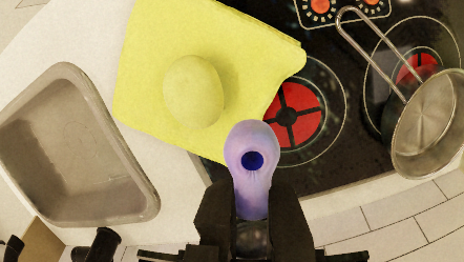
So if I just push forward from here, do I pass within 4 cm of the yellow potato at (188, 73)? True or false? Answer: False.
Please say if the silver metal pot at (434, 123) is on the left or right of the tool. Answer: right
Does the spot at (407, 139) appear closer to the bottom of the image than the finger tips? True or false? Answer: False.
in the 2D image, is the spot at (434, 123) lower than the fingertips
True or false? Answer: False.
